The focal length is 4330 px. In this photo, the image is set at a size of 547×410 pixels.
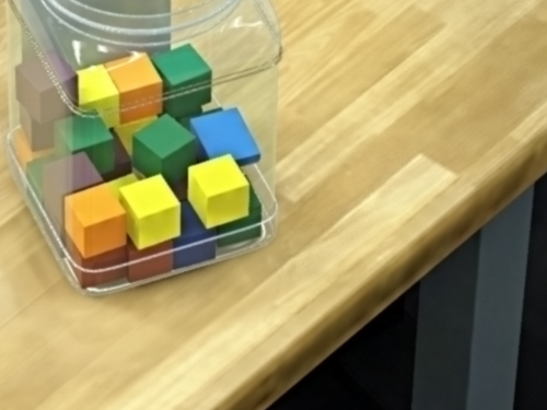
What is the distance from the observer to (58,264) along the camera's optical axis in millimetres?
2362

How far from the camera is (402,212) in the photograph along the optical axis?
239.5 centimetres

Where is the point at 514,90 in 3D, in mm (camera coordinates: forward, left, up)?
(2464, -137, 65)

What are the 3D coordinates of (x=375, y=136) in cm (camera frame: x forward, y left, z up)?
(243.6, -5.8, 3.9)

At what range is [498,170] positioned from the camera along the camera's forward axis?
7.942ft

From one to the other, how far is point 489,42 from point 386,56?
0.061 meters

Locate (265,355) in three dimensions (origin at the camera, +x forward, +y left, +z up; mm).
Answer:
(2319, 4, -81)

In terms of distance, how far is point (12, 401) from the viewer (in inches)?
90.26

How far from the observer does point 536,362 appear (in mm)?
3314

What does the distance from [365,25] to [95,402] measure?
1.074 ft

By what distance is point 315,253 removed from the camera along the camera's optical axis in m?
2.372

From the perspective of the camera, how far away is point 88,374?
7.569 feet

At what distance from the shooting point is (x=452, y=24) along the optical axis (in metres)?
2.500

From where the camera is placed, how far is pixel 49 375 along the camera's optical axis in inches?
90.79
